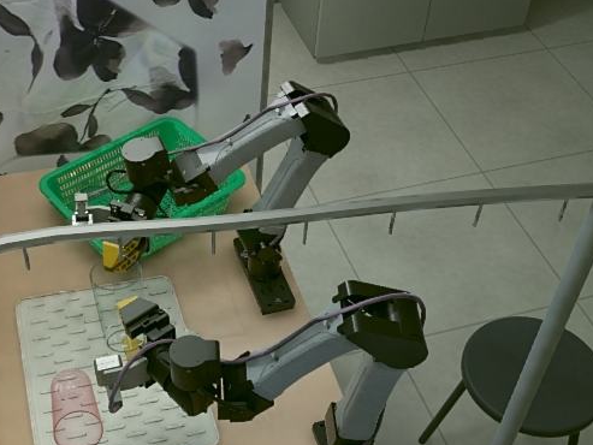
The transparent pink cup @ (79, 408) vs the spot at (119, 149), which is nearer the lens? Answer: The transparent pink cup @ (79, 408)
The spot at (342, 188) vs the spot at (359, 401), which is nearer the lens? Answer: The spot at (359, 401)
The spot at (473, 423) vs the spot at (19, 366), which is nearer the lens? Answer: The spot at (19, 366)
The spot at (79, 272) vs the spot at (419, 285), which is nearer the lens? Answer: The spot at (79, 272)
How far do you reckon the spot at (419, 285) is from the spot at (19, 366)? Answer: 1.5 m
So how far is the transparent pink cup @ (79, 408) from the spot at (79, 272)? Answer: 0.4 m
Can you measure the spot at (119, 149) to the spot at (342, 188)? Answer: 1.3 m
